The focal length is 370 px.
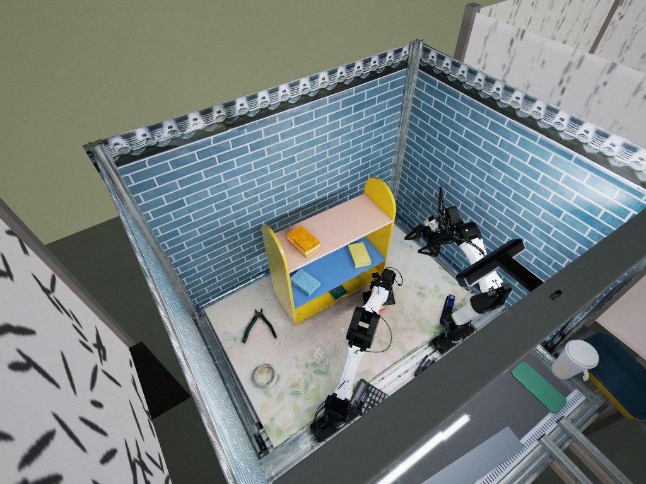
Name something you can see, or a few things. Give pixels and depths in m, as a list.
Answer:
- white lidded container (567, 370): 1.411 m
- green slab (530, 383): 1.458 m
- yellow cleaning sponge (359, 260): 1.676 m
- shelf (376, 228): 1.492 m
- blue cleaning sponge (308, 282): 1.607 m

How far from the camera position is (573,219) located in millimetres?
1224

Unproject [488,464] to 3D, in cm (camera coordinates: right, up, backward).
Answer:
(58.0, -78.2, -128.6)

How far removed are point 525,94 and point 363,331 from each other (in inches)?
36.85

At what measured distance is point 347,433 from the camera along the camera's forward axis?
0.514m

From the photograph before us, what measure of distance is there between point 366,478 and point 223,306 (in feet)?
4.476

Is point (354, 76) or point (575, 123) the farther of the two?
point (354, 76)

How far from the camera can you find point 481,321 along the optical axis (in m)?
1.657

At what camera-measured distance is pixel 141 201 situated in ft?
4.079

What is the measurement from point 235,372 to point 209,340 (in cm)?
23.0

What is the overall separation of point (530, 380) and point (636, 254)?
3.129ft

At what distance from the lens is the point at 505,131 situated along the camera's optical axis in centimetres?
129.0

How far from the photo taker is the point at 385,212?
154.1cm

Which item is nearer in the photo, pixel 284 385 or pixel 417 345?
pixel 284 385

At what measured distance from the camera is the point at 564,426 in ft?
4.401

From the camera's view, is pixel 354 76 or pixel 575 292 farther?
pixel 354 76

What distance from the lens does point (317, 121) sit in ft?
4.684

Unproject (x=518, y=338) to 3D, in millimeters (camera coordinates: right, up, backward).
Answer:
(320, -158, -600)
